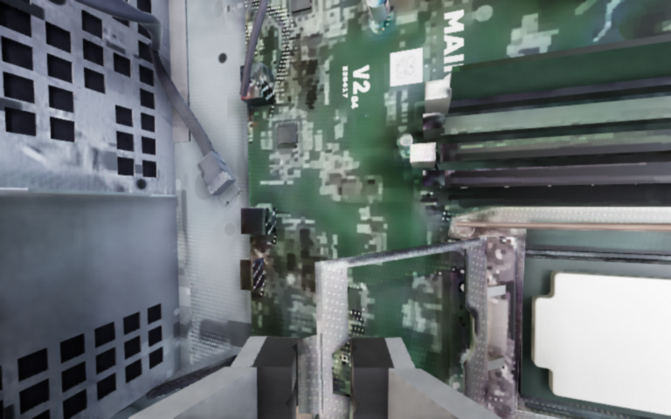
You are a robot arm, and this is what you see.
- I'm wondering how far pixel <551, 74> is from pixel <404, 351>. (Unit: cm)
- It comes to 8.6 cm.
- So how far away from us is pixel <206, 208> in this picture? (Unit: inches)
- About 6.4 in.
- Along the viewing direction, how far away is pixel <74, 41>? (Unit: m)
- Looks like 0.121 m.
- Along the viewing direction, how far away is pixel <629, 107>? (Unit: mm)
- Estimated at 84 mm.
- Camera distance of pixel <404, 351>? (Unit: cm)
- 7.2 cm or so.
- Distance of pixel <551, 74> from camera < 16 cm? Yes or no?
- Yes.
